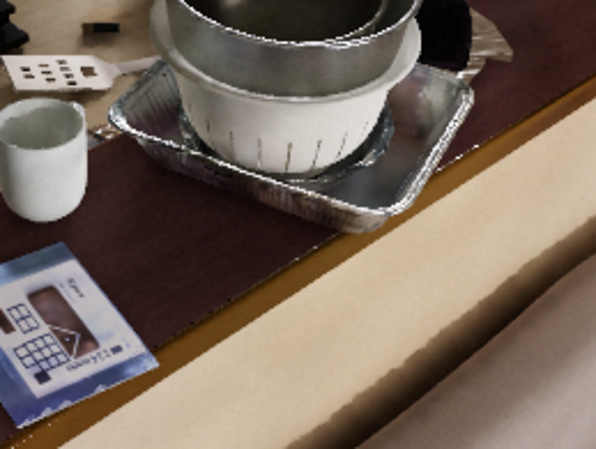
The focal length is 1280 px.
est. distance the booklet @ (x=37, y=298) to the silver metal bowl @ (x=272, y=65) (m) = 0.30
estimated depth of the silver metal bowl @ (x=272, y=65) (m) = 1.17
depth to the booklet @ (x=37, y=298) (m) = 1.20
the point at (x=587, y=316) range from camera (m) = 1.77
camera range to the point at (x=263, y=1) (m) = 1.36
